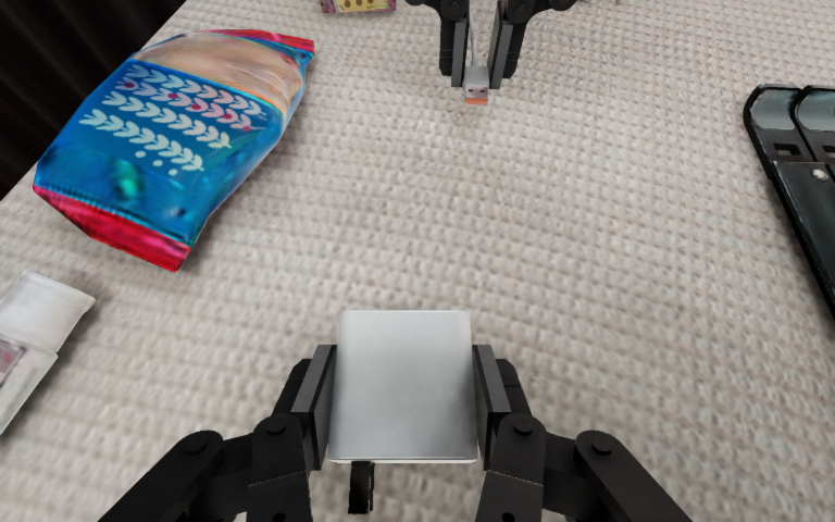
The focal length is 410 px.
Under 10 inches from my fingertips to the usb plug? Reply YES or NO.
YES.
